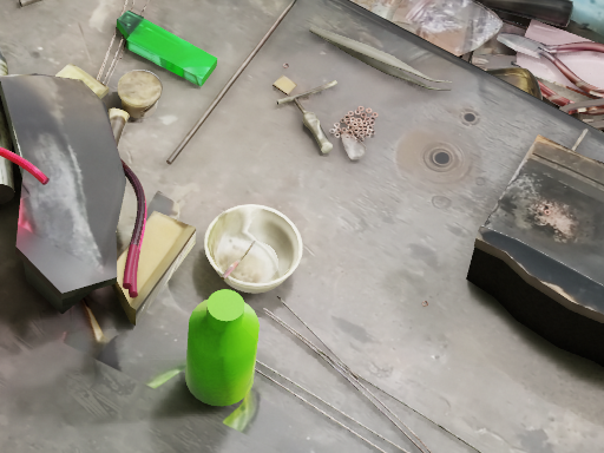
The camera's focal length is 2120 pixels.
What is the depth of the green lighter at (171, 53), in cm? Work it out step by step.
True size ≈ 8.3 cm
Edge pixels: (116, 22), (209, 74)
Apparent size = √((209 - 116)² + (74 - 22)²) = 107 px
Depth = focal length × true size / apparent size = 2120 × 8.3 / 107 = 164.4 cm
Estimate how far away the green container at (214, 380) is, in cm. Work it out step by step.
True size ≈ 4.5 cm
Edge pixels: (187, 344), (256, 350)
Apparent size = √((256 - 187)² + (350 - 344)²) = 69 px
Depth = focal length × true size / apparent size = 2120 × 4.5 / 69 = 138.3 cm
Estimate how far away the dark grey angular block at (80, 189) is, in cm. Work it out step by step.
True size ≈ 7.3 cm
Edge pixels: (21, 195), (126, 185)
Apparent size = √((126 - 21)² + (195 - 185)²) = 105 px
Depth = focal length × true size / apparent size = 2120 × 7.3 / 105 = 147.4 cm
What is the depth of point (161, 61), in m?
1.574
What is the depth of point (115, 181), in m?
1.469
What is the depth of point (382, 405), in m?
1.425
